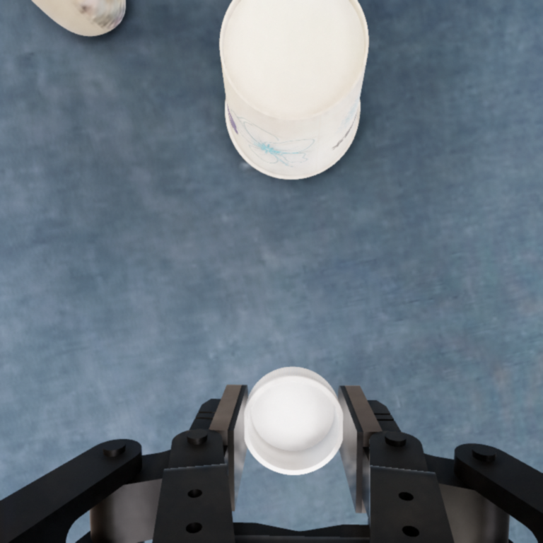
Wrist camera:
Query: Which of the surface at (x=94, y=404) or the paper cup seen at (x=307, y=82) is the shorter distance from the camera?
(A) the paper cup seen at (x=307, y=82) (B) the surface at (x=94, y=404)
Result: A
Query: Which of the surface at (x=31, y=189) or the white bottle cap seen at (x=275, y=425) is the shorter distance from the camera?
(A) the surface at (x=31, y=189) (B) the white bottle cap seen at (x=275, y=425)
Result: B
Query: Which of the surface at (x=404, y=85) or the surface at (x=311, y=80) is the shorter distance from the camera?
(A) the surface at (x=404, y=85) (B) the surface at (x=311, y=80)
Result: B
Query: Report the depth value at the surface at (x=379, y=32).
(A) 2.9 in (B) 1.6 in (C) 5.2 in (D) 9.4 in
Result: D
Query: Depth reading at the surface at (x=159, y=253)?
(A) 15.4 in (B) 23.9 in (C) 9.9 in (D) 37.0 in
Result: C
